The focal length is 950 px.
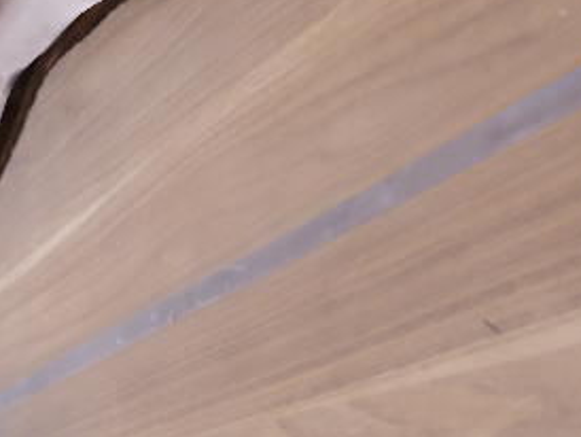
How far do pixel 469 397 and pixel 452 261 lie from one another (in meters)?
0.051

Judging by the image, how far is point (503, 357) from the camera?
328 millimetres

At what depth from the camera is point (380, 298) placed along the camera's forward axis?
38.9 cm

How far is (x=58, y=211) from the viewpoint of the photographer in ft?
2.379

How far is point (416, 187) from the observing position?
1.237 feet

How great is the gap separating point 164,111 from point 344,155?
0.637ft

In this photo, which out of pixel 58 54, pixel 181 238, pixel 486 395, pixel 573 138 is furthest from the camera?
pixel 58 54

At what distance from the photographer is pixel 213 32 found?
53.9 centimetres

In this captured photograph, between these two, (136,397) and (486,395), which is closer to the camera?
(486,395)

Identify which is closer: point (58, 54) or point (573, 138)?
point (573, 138)

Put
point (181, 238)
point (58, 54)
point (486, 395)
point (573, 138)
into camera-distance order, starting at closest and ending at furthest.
point (573, 138) → point (486, 395) → point (181, 238) → point (58, 54)

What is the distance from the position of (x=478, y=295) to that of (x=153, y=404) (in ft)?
0.903

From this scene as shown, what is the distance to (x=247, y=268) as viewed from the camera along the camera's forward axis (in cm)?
48.2

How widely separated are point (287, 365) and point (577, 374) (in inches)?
6.78

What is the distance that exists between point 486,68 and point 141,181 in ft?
0.996

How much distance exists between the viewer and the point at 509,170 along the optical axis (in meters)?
0.335

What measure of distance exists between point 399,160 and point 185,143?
19.8cm

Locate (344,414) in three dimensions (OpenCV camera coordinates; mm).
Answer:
(23, 84, 402)

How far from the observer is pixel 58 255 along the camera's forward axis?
71.6 centimetres

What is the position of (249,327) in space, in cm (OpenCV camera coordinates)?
(-2.1, 5.5, 47.5)

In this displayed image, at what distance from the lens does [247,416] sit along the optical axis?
1.537ft

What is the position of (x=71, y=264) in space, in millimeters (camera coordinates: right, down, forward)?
(-159, 33, 693)
